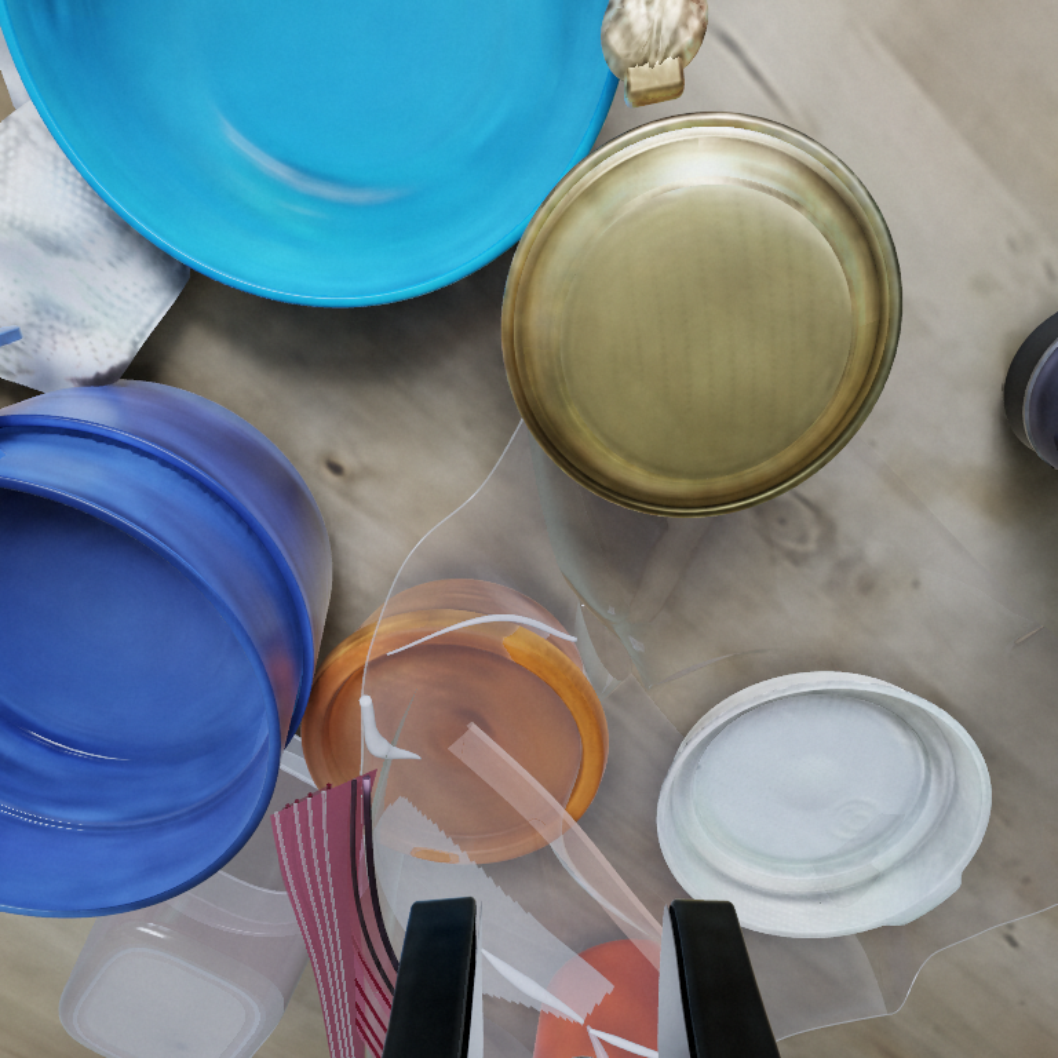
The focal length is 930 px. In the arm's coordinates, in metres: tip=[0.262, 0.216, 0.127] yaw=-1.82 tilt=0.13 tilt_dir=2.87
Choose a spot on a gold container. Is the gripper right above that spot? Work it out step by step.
Gold container: pixel (729, 342)
Going straight down, the gripper lands at: (547, 516)
Offset right in the picture ≈ 0.031 m
Offset up in the picture ≈ 0.047 m
Picture right, in the arm's axes = (cos(yaw), sin(yaw)) = (cos(-1.82), sin(-1.82)) = (-0.247, -0.969)
Picture up, in the arm's axes = (-sin(yaw), cos(yaw)) = (0.969, -0.247)
Move = offset right * picture right + offset up * picture up = 0.031 * (-0.247, -0.969) + 0.047 * (0.969, -0.247) = (0.038, -0.042) m
Goal = tip + move = (0.262, 0.216) + (0.038, -0.042) = (0.300, 0.174) m
Distance to move = sqrt(0.038^2 + (-0.042)^2) = 0.057 m
Lined up (within 0.02 m)? 0.057 >= 0.02, so no
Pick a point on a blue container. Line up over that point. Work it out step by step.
Blue container: pixel (305, 555)
Going straight down, the gripper lands at: (547, 516)
Offset right in the picture ≈ -0.057 m
Offset up in the picture ≈ -0.010 m
Picture right, in the arm's axes = (cos(yaw), sin(yaw)) = (cos(-1.82), sin(-1.82)) = (-0.247, -0.969)
Picture up, in the arm's axes = (-sin(yaw), cos(yaw)) = (0.969, -0.247)
Move = offset right * picture right + offset up * picture up = -0.057 * (-0.247, -0.969) + (-0.010) * (0.969, -0.247) = (0.004, 0.058) m
Goal = tip + move = (0.262, 0.216) + (0.004, 0.058) = (0.266, 0.274) m
Distance to move = sqrt(0.004^2 + 0.058^2) = 0.058 m
Lined up to begin with (within 0.02 m)? 0.058 >= 0.02, so no
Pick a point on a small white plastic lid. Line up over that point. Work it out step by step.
Small white plastic lid: pixel (783, 751)
Going straight down, the gripper lands at: (547, 516)
Offset right in the picture ≈ 0.072 m
Offset up in the picture ≈ -0.091 m
Picture right, in the arm's axes = (cos(yaw), sin(yaw)) = (cos(-1.82), sin(-1.82)) = (-0.247, -0.969)
Picture up, in the arm's axes = (-sin(yaw), cos(yaw)) = (0.969, -0.247)
Move = offset right * picture right + offset up * picture up = 0.072 * (-0.247, -0.969) + (-0.091) * (0.969, -0.247) = (-0.106, -0.047) m
Goal = tip + move = (0.262, 0.216) + (-0.106, -0.047) = (0.156, 0.169) m
Distance to move = sqrt((-0.106)^2 + (-0.047)^2) = 0.116 m
Lined up to begin with (within 0.02 m)? 0.116 >= 0.02, so no
